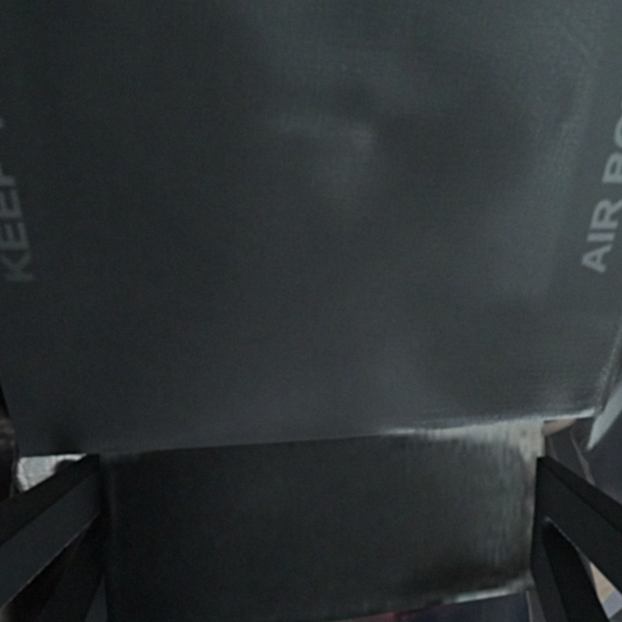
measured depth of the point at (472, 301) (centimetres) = 8
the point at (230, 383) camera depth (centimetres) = 8
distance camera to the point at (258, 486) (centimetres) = 9
